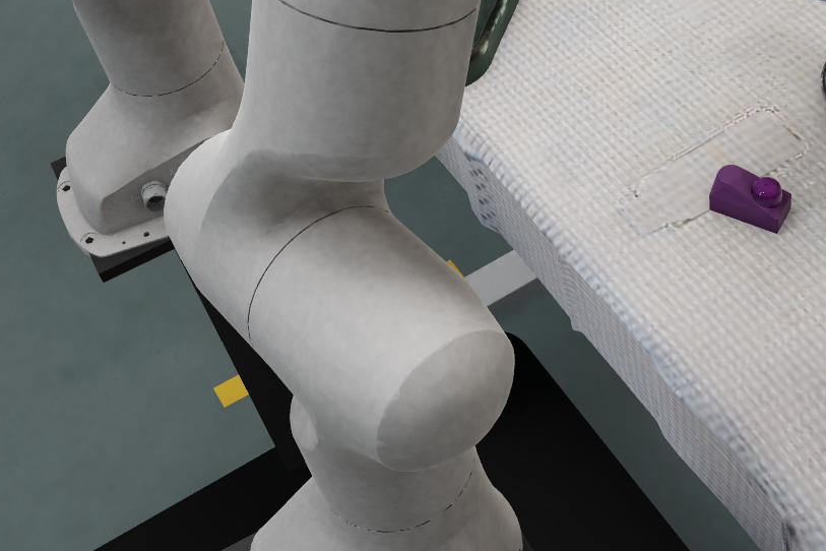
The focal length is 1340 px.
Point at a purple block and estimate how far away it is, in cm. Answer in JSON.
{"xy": [760, 211], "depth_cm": 115.5}
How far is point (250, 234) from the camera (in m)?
0.722
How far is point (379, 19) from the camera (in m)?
0.601
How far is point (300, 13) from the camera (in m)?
0.608
